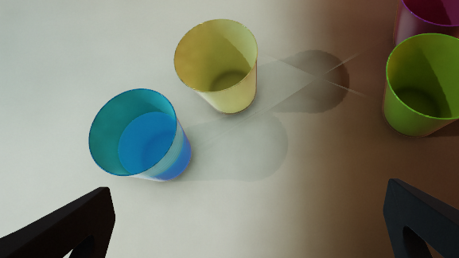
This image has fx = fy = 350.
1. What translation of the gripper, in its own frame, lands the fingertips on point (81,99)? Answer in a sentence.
Using the gripper's own axes, the move from the fingertips to point (81,99) is 200 mm left, 98 mm down and 280 mm forward.
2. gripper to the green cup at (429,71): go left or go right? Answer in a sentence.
The lateral correction needed for the green cup at (429,71) is to the right.
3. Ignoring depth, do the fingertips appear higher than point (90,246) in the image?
Yes.
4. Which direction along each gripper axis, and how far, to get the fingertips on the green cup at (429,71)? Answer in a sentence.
The fingertips will meet the green cup at (429,71) after a gripper-frame move of 165 mm right, 39 mm down and 217 mm forward.
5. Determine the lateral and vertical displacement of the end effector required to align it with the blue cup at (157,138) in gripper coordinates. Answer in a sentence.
The sideways and vertical offset from the gripper's axis to the blue cup at (157,138) is 88 mm left and 95 mm down.
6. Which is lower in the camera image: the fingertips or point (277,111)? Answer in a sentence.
In the camera image, the fingertips appear lower than point (277,111).
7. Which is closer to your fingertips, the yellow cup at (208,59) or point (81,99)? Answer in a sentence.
Of the yellow cup at (208,59) and point (81,99), the one the claw is nearest to is the yellow cup at (208,59).
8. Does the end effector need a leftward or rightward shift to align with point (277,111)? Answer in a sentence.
Relative to the gripper, point (277,111) is on the right.
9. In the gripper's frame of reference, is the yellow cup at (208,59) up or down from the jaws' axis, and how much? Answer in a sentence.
For the arm to point straight at the yellow cup at (208,59), its up/down shift in the gripper frame is 41 mm down.
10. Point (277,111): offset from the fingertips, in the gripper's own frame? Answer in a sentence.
The fingertips will meet point (277,111) after a gripper-frame move of 26 mm right, 92 mm down and 239 mm forward.
